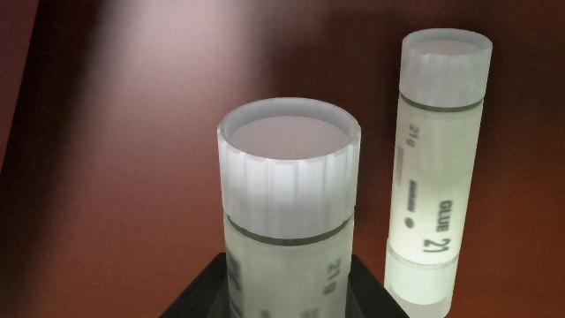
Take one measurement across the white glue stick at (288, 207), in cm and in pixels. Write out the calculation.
Real span ≈ 2.2 cm
Endpoints: (223, 207), (354, 207)
Span in the image = 354 − 223 = 131 px
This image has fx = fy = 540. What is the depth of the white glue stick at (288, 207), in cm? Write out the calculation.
Depth = focal length × real span ÷ span in the image = 540 × 2.2 ÷ 131 = 9.1 cm
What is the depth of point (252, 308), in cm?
9.7
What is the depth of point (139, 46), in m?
0.16
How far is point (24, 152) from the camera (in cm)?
18.1
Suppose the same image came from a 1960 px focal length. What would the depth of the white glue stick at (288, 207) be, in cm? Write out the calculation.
Depth = focal length × real span ÷ span in the image = 1960 × 2.2 ÷ 131 = 32.9 cm
